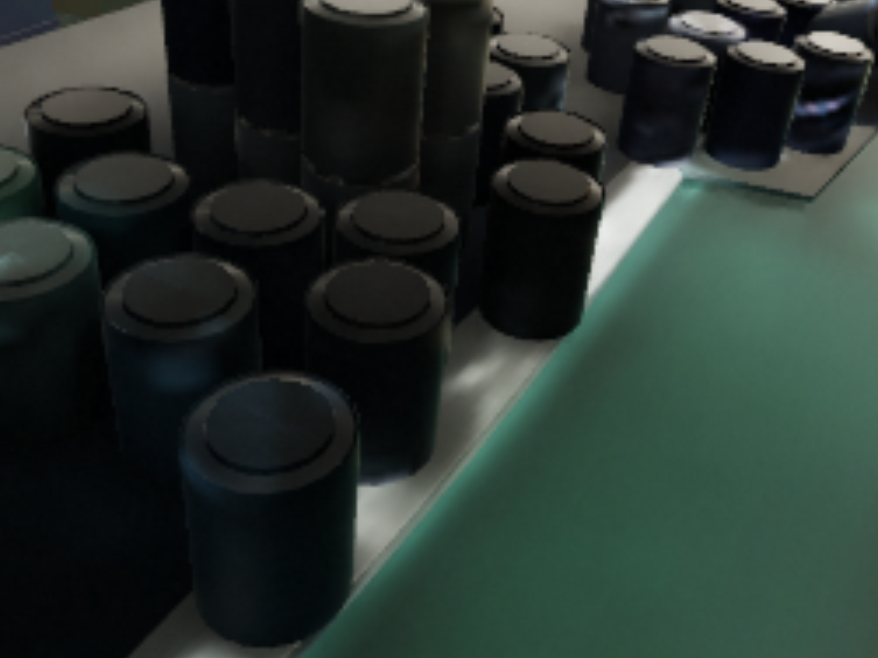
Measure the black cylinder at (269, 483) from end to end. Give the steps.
Real size ≈ 9.8 cm
Opposite edges: (269, 371), (269, 647)
Size in pixels = 647 - 371 = 276 px
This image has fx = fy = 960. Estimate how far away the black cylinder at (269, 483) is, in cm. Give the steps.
Distance = focal length · real size / size in pixels = 960 · 9.8 / 276 = 34.1 cm
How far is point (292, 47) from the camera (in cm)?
48.4
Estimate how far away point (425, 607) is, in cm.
38.5
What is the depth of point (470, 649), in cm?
37.1
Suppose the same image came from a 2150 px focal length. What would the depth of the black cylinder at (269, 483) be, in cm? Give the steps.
Distance = focal length · real size / size in pixels = 2150 · 9.8 / 276 = 76.3 cm
